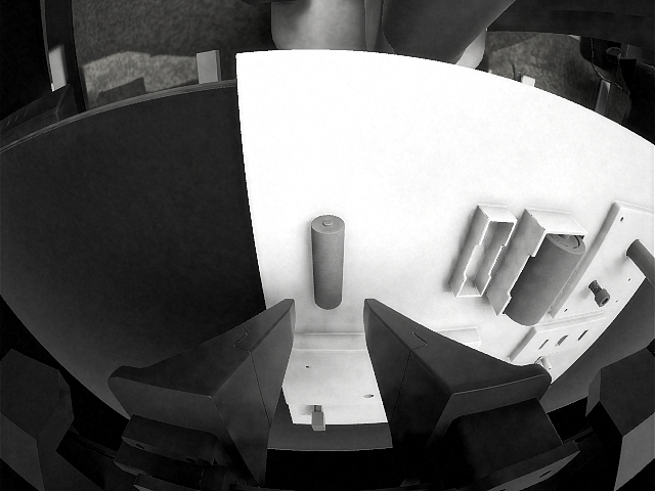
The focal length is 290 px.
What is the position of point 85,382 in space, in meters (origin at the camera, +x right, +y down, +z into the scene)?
(-0.427, 0.241, 0.340)

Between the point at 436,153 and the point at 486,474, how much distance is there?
114 mm

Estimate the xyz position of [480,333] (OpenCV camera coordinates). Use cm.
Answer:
(12.1, 7.0, 19.9)

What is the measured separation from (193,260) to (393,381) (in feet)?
0.44

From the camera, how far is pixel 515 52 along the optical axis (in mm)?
655

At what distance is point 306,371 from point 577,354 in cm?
35.0

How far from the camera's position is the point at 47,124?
0.12m

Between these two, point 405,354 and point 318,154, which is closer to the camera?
point 405,354

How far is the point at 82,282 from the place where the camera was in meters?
0.18

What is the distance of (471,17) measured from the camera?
0.674 feet

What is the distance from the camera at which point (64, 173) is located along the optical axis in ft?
0.39

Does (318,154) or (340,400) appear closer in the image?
(318,154)

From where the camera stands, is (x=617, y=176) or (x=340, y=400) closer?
(x=617, y=176)

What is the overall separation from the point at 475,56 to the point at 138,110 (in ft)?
2.34

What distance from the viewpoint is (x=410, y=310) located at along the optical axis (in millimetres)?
177

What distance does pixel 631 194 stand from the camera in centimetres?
11.8

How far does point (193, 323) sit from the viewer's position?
200 millimetres

